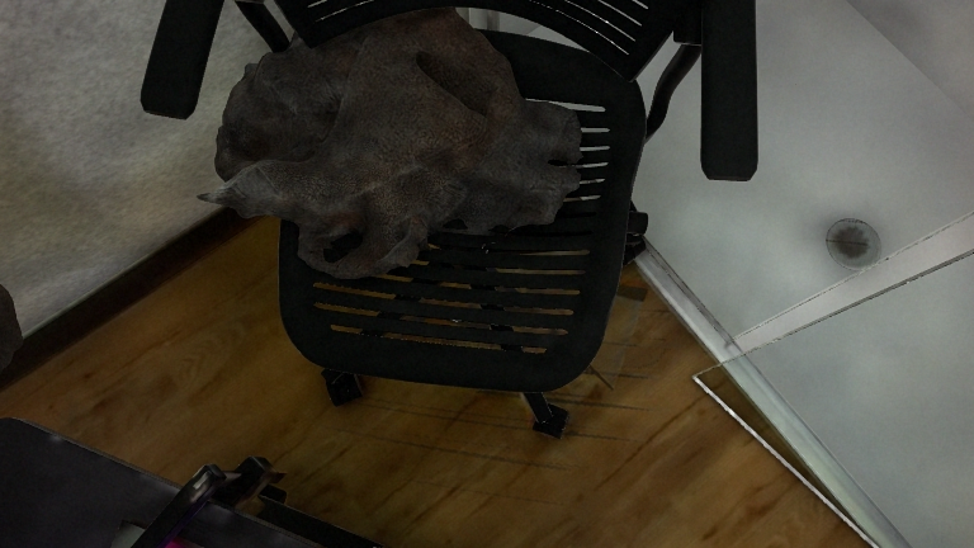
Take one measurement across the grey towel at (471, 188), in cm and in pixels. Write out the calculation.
Actual span ≈ 37.9 cm
Endpoints: (310, 267), (581, 135)
Apparent span = √((581 − 310)² + (267 − 135)²) = 301 px
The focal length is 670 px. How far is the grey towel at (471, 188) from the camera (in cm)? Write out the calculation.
Depth = focal length × actual span ÷ apparent span = 670 × 37.9 ÷ 301 = 84.4 cm
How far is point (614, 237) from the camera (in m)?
0.820
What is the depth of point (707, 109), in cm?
63.8
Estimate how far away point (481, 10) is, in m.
1.257
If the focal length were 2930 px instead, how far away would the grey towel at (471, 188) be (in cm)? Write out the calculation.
Depth = focal length × actual span ÷ apparent span = 2930 × 37.9 ÷ 301 = 368.9 cm
